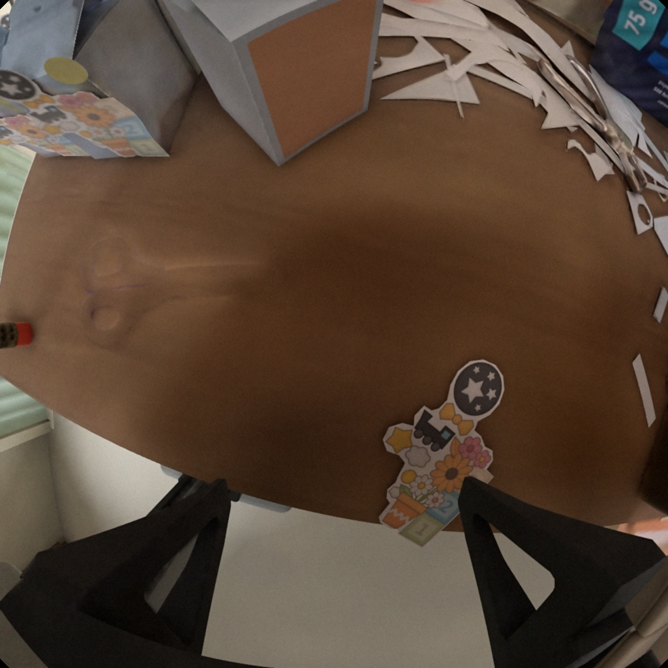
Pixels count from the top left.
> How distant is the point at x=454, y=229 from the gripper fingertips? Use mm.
Looks like 137 mm.
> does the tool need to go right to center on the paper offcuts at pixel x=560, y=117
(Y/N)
Y
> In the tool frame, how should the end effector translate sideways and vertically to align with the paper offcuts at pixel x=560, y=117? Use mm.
The gripper should go 152 mm right and 192 mm up.
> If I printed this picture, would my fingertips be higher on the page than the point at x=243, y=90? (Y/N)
N.
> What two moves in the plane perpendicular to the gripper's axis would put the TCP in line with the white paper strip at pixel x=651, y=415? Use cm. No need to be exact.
The sideways and vertical offset from the gripper's axis to the white paper strip at pixel x=651, y=415 is 24 cm right and 2 cm down.
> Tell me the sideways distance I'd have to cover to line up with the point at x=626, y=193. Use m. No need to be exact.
Close to 0.21 m right.
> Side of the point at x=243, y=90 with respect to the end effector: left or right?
Left, no doubt.
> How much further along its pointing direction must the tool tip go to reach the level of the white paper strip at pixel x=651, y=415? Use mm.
About 47 mm along the axis.
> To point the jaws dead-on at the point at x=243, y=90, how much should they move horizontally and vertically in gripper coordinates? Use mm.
To center the point at x=243, y=90 on the tool axis, the gripper moves 38 mm left and 149 mm up.
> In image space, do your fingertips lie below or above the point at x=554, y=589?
In the 2D image, the fingertips are above the point at x=554, y=589.
